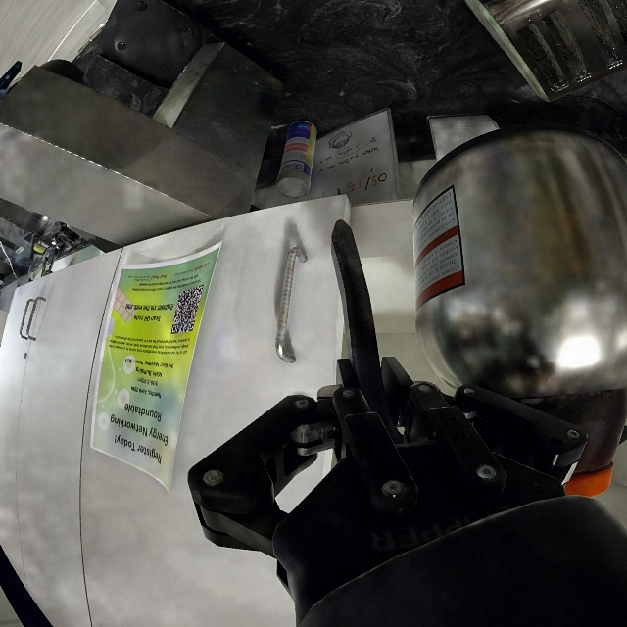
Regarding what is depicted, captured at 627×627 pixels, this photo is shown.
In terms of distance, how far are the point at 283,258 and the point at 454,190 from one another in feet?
0.711

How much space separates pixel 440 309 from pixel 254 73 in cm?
62.4

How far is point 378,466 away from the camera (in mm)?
75

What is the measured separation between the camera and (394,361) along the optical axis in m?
0.158

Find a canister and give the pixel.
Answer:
(300, 159)

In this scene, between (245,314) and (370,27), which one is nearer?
(245,314)

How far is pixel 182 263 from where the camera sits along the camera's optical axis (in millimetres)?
392

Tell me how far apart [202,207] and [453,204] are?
1.162 ft

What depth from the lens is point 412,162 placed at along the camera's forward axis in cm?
69.0

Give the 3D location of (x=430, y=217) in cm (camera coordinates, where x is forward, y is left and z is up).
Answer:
(15.8, -6.2, 5.1)

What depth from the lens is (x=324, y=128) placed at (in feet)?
2.429

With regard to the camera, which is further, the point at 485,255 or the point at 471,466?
the point at 485,255

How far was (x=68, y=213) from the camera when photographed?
1.301 feet

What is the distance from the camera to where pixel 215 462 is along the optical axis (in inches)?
3.17

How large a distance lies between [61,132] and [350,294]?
0.397 metres

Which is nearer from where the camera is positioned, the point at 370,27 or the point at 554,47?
the point at 554,47

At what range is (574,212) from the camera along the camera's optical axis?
95 millimetres

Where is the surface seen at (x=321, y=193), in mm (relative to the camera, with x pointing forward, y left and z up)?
(715, -19, 281)
